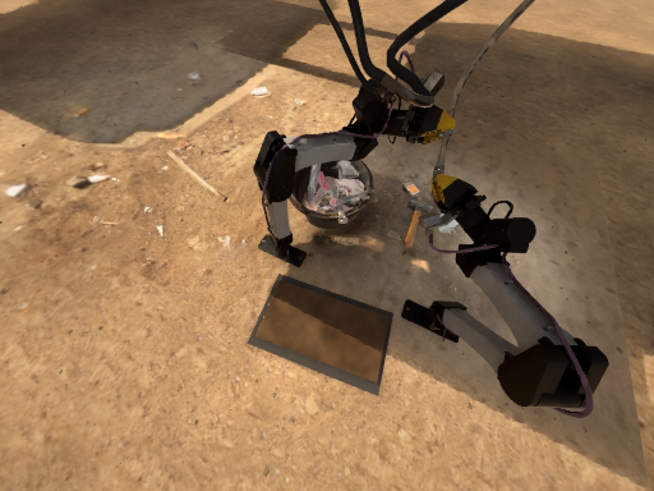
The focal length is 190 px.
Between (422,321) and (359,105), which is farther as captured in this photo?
(422,321)

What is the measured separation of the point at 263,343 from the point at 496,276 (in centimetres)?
68.3

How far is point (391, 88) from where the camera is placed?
34.0cm

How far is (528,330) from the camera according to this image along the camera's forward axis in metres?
0.33

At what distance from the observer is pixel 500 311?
15.40 inches

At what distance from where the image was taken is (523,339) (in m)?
0.34

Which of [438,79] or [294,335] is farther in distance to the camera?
[294,335]

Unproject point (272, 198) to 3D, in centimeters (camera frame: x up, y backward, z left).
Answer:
(11.1, -45.3, 12.9)

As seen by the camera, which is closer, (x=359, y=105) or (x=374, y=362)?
(x=359, y=105)

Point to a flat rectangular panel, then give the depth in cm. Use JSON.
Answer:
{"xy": [322, 366], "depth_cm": 63.0}

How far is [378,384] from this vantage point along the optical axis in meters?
0.61

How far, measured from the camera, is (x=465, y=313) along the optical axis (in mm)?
526

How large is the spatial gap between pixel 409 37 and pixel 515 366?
0.59m

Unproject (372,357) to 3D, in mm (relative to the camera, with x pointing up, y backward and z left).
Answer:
(-365, -623, -148)

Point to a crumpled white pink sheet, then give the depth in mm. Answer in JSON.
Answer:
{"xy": [354, 186], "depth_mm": 855}

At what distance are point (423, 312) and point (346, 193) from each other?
57.5 cm

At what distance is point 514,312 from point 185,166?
135.6 centimetres

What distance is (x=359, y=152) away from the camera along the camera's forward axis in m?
0.51

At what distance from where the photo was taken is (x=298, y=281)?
0.74m
